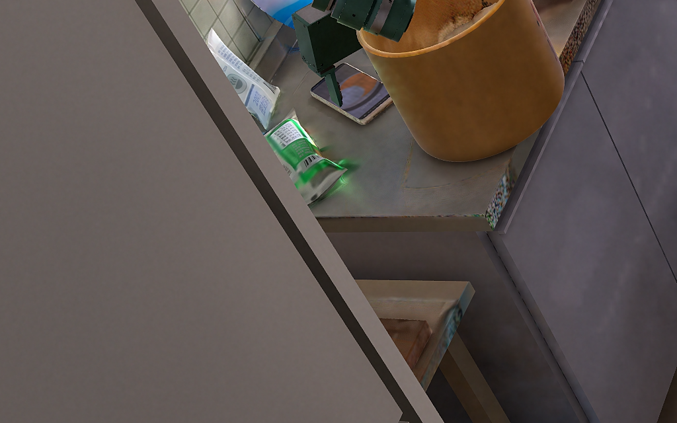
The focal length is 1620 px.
Q: Range to point (578,78)?
A) 2.43 m
B) 4.54 m
C) 1.30 m
A: A)
Q: How far from the camera would you say point (12,117) is?
A) 0.84 m
B) 1.64 m
A: A)
Q: What's the 3D distance point (63,275) to point (12,117)?
A) 0.09 m
B) 0.04 m
A: A)
Q: the depth at point (395,232)?
A) 3.31 m
B) 6.91 m
C) 4.78 m
D) 2.29 m
A: D)
Q: Can you tell me whether point (630,188) or point (63,275) is closer to the camera?
A) point (63,275)
B) point (630,188)
A: A)
Q: How far do you reckon point (630,188) is from point (395,232)?
A) 0.48 m
B) 0.29 m
C) 0.10 m
D) 0.17 m
A: A)
Q: Let me know the depth of point (424,147).
A) 1.44 m
B) 2.30 m
A: B)
Q: What's the camera depth reading for point (648,232)?
A) 4.10 m
B) 2.62 m
C) 6.40 m
D) 10.01 m
A: B)
